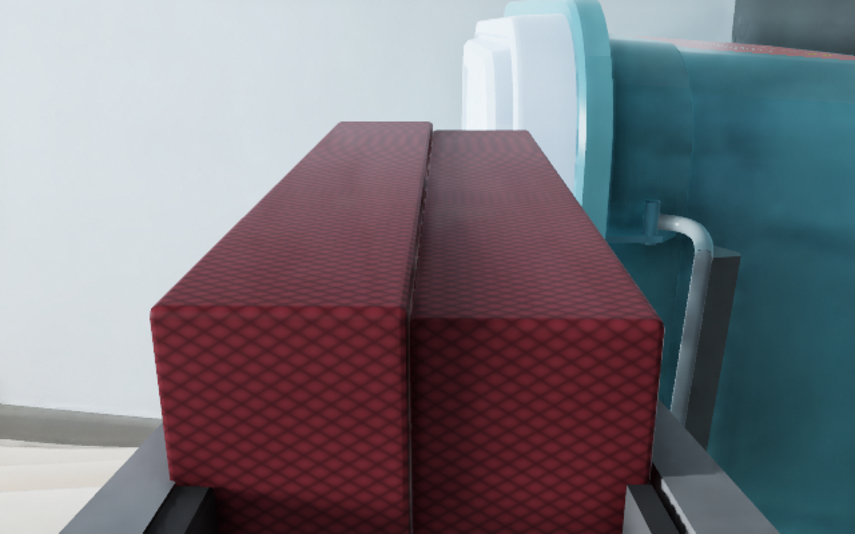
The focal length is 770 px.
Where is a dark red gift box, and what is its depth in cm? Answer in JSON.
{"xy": [397, 291], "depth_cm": 6.0}
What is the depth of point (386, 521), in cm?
6.2
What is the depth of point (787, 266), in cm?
21.2
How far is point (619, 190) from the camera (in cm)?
20.2
